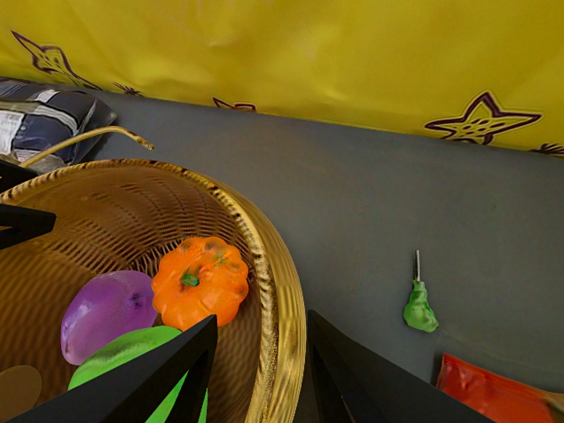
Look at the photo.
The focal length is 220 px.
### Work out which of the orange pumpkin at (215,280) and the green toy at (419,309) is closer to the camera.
orange pumpkin

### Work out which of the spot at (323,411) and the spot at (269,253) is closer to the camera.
spot at (323,411)

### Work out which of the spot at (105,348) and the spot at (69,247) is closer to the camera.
spot at (105,348)

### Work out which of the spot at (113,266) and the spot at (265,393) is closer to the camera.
spot at (265,393)

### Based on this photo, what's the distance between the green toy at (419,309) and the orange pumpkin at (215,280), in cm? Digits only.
18.6

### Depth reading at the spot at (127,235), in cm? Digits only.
23.1

